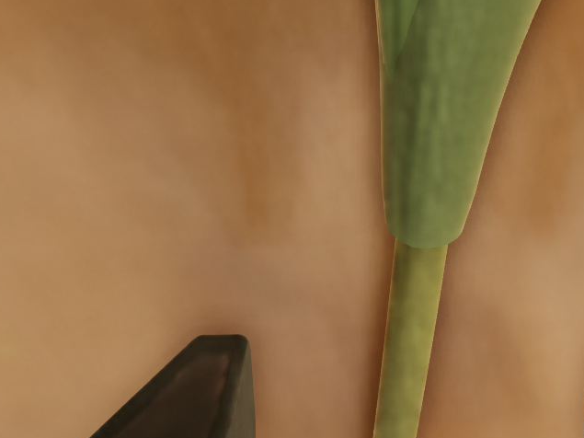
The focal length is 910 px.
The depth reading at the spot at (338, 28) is 70 millimetres.
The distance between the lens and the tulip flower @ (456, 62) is 53 millimetres.
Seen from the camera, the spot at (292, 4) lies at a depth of 70 millimetres.
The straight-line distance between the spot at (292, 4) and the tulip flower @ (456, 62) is 21 millimetres.
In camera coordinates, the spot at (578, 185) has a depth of 77 millimetres.
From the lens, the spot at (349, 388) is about 92 millimetres away.
